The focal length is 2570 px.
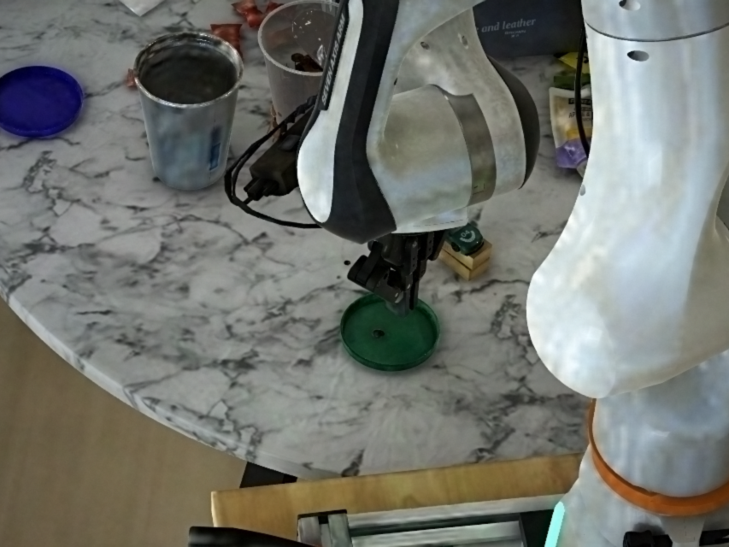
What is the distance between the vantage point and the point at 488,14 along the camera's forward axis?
2.392 meters

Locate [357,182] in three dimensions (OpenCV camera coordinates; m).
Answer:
(-0.005, -0.066, 1.865)

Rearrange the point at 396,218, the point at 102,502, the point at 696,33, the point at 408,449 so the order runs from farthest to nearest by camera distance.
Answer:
the point at 102,502, the point at 408,449, the point at 396,218, the point at 696,33

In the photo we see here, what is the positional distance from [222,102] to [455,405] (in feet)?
1.096

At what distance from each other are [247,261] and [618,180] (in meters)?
0.704

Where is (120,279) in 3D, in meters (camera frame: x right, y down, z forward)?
(-0.212, 0.006, 2.248)

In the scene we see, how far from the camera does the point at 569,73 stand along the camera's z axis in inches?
96.21

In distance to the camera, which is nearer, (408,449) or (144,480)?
(408,449)

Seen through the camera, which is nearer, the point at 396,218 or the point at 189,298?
the point at 396,218

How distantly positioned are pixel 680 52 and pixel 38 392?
1.685 m

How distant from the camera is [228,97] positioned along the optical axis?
2238 millimetres

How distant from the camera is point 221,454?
3.065m

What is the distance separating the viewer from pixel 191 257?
2269 millimetres

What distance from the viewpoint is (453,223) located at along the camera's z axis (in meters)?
2.007

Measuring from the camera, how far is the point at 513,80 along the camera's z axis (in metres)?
1.942

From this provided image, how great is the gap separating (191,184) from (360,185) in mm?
472

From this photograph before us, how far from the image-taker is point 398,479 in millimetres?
2051

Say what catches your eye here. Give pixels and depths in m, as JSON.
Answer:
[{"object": "tan block", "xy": [451, 261], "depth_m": 2.265}, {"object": "steel tumbler", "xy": [197, 139], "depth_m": 2.260}, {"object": "blue lid", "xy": [33, 111], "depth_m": 2.378}]
